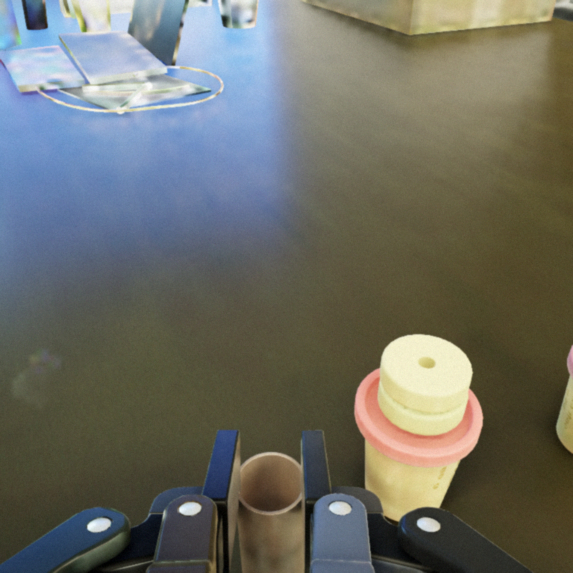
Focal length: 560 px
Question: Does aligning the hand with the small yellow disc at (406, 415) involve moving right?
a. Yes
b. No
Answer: a

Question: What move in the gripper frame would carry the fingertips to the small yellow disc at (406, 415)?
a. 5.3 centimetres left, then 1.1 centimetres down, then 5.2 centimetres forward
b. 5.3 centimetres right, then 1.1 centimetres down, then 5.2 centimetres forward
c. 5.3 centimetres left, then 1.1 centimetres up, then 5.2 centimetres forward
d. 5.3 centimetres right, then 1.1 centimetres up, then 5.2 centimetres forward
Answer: b

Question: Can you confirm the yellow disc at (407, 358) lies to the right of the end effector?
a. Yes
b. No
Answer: a

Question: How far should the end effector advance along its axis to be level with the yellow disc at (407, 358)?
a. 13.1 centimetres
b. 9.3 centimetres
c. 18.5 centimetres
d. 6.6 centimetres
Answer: d

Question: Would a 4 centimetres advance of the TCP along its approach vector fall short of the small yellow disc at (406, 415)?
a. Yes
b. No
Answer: a

